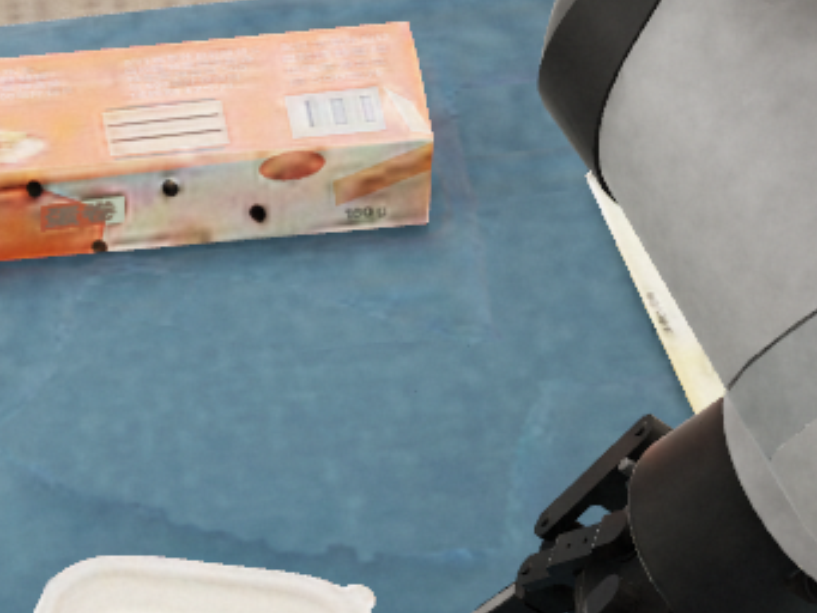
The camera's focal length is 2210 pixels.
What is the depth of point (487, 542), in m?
0.92
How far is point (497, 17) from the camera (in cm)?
114.4
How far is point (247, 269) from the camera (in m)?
1.03
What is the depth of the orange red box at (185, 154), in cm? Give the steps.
Physical span ≈ 10.1 cm
Opposite edges: (175, 43), (193, 243)
Span in the image = √((193 − 175)² + (243 − 43)²) = 201 px
Distance from the camera = focal length × physical span / span in the image = 2210 × 10.1 / 201 = 111.0 cm
